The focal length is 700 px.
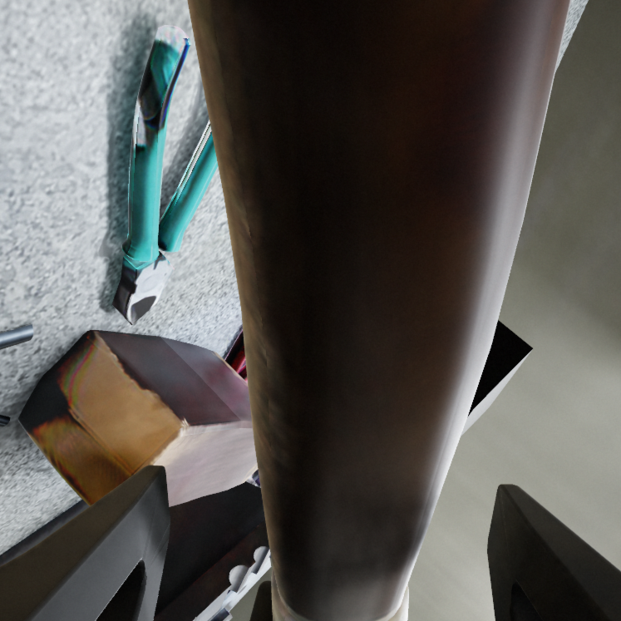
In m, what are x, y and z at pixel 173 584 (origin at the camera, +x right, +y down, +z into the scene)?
(-0.103, 0.205, 0.522)

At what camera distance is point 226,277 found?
44.1 cm

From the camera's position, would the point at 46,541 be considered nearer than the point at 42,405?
Yes

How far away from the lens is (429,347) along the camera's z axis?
0.213 ft

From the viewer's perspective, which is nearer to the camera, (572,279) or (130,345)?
(130,345)

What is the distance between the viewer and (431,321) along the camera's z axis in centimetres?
6.2

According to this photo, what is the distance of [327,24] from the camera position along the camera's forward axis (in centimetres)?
4.2

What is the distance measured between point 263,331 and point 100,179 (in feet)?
0.814

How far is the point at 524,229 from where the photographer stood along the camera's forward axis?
1416 mm

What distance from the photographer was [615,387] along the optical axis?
148.7 centimetres

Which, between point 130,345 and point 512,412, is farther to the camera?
point 512,412

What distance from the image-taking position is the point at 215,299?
1.479ft

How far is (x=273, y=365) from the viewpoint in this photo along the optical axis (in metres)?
0.072

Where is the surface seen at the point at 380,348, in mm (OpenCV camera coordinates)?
(6, 4, 64)

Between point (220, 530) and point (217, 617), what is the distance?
50.9 cm

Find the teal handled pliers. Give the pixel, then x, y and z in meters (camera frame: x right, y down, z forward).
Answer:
(145, 236), at (-0.075, -0.034, 0.317)

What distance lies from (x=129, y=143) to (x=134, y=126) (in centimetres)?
1.9

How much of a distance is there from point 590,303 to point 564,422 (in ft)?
1.329
